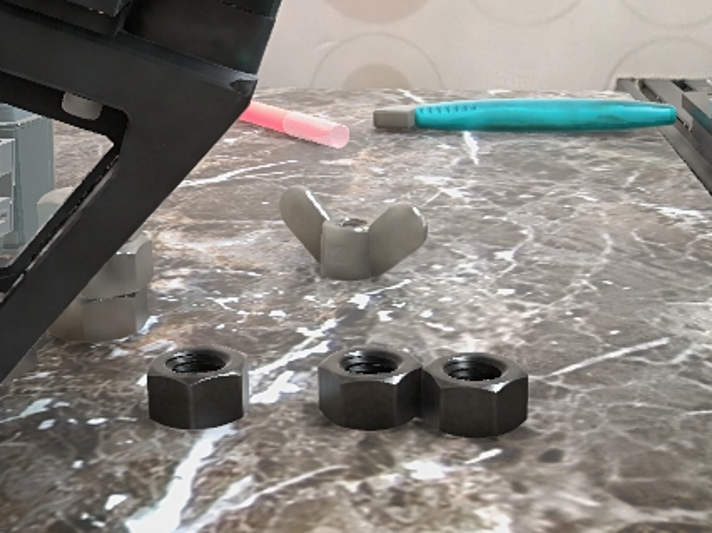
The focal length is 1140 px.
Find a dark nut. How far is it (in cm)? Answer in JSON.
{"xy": [194, 391], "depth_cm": 24.2}
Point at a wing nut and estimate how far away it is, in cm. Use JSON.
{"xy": [338, 253], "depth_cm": 34.9}
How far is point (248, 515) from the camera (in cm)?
20.9
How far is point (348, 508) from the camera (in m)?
0.212
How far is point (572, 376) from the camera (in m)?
0.275
